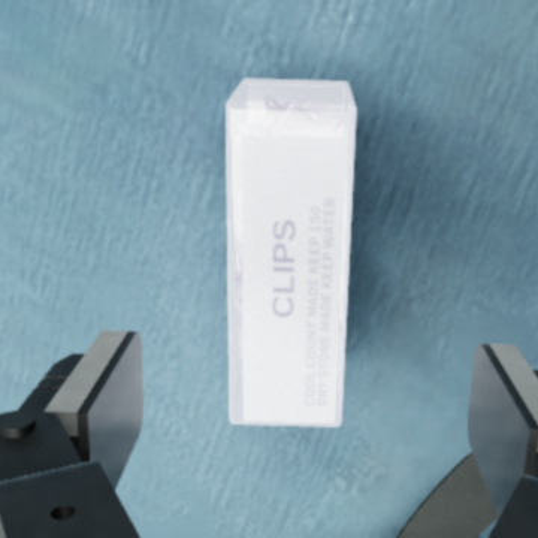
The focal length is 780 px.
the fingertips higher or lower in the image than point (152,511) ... Higher
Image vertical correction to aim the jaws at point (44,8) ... Up
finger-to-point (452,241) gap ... 0.101 meters
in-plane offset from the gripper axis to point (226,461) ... Left 0.028 meters, down 0.075 meters
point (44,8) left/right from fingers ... Left 0.074 meters
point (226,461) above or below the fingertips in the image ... Below
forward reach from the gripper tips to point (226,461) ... 0.096 meters
